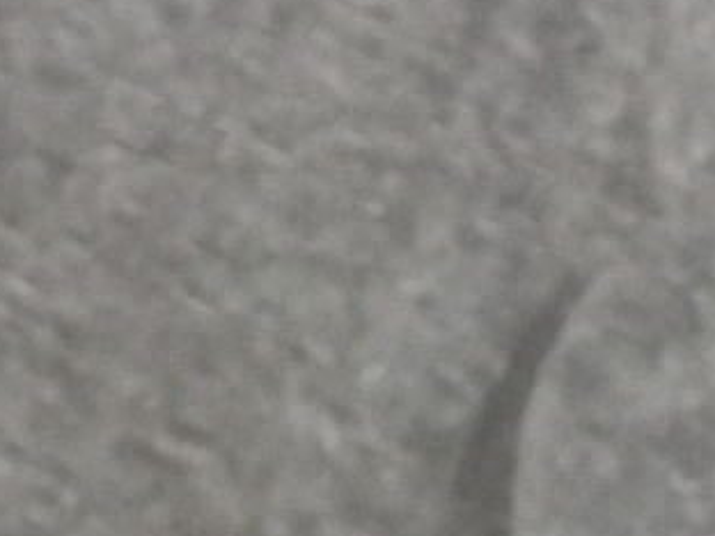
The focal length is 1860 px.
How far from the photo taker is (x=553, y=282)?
0.21m

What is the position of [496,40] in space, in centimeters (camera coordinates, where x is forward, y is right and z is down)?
(21.2, 1.6, -2.6)

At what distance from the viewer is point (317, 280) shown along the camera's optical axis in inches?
8.66

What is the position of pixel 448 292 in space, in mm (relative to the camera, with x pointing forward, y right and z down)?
(214, 10, 3)

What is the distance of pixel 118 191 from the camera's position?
22.3cm

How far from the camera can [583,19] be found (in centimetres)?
20.7

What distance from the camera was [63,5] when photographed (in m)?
0.22

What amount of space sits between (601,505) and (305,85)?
0.06 m

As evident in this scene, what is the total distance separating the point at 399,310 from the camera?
0.22 m

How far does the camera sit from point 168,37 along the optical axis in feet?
0.72

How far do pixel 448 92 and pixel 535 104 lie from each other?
0.43 inches

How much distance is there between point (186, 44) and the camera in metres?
0.22

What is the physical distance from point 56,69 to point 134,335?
3.2 cm

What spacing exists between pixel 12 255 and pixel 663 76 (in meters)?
0.08

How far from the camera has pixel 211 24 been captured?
220mm

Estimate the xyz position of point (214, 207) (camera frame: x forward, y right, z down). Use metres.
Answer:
(0.222, -0.016, -0.007)
